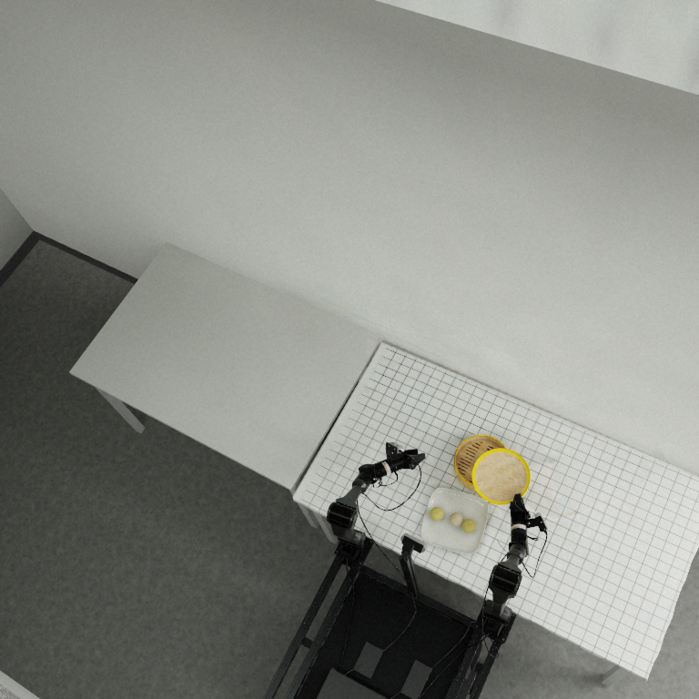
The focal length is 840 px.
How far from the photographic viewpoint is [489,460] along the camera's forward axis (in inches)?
127.44

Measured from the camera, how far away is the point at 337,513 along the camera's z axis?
2904 millimetres

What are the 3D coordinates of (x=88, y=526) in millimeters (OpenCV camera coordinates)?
(-1323, 898, 4259)

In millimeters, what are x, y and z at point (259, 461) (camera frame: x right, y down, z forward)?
(-373, 468, 3497)

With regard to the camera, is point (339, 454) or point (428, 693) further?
point (339, 454)

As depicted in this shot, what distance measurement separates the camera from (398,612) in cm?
318.7

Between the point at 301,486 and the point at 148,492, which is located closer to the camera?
the point at 301,486

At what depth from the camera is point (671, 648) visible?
3.67m

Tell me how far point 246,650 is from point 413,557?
1.14 m

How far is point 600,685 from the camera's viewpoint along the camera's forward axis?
143.02 inches

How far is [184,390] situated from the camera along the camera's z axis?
12.121 feet

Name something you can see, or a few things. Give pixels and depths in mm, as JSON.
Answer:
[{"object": "bamboo steamer lid", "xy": [501, 473], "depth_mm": 3223}, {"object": "white square plate", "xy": [471, 505], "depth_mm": 3295}]

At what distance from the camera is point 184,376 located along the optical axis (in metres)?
3.73

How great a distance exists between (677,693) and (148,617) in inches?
94.64

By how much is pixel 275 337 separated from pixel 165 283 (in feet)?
2.08

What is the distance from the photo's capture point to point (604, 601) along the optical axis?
3.08m

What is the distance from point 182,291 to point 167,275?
0.13 meters
